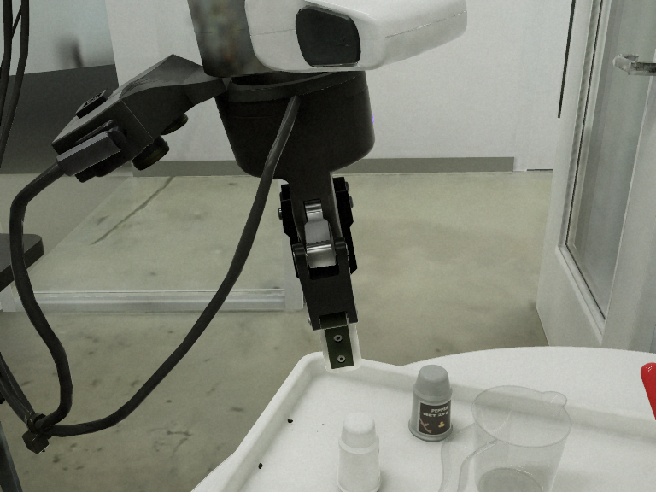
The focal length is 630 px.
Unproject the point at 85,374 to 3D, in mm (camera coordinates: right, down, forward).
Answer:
(-773, 410, 2009)

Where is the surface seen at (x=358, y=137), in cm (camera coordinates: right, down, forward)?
(1.5, -5.4, 31.2)

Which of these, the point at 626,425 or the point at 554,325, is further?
the point at 554,325

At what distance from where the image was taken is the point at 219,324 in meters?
2.282

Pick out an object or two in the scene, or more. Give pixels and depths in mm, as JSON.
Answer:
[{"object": "grey pepper shaker", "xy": [433, 424], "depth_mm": 622}, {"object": "white salt shaker", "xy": [351, 472], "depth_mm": 556}, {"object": "clear container", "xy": [517, 433], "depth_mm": 582}]

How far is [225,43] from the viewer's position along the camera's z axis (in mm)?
281

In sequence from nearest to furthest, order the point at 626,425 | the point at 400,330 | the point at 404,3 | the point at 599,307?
the point at 404,3
the point at 626,425
the point at 599,307
the point at 400,330

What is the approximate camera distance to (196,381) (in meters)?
1.964

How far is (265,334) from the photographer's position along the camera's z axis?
7.255ft

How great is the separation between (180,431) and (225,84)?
1604 millimetres

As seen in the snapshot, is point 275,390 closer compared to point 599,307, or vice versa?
point 599,307

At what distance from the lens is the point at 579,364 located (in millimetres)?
757

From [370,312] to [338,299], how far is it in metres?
2.044

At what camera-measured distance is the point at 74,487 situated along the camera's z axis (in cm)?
156.6

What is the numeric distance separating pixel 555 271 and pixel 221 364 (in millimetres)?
1119

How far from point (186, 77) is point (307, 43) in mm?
82

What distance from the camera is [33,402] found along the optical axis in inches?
74.06

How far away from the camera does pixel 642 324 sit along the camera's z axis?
4.264 feet
